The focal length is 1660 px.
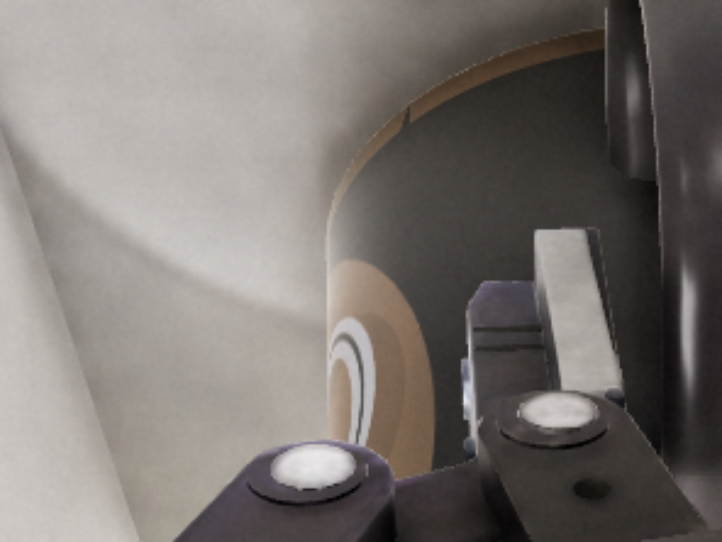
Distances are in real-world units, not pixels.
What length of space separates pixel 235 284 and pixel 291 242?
14mm

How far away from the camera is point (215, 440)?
28.9 cm

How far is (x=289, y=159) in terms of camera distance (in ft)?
0.748

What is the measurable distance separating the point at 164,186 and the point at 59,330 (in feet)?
0.132

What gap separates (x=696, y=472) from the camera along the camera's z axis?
15.4 centimetres

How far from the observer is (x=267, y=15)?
20.6cm

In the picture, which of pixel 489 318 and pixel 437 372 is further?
pixel 437 372

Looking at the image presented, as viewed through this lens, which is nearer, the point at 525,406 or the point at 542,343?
the point at 525,406

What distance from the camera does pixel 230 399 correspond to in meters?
0.278

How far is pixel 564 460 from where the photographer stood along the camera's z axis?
118mm

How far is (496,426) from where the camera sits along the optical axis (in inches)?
4.84

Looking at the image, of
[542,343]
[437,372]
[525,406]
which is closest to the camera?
[525,406]

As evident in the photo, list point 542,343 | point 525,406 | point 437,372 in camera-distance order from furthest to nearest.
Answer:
point 437,372 > point 542,343 > point 525,406

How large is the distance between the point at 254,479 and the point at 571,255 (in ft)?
0.165

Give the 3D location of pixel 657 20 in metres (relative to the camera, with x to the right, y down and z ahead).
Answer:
(0.027, -0.023, 0.152)

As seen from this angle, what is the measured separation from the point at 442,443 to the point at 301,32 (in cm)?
5.6

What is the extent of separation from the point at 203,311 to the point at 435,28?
2.77 inches

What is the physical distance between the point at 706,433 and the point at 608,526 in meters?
0.045

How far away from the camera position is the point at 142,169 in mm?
230

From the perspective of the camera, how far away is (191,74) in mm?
214

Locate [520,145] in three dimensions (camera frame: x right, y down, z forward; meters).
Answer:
(0.019, -0.015, 0.199)

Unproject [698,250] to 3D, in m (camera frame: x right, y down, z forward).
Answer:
(0.030, -0.002, 0.146)
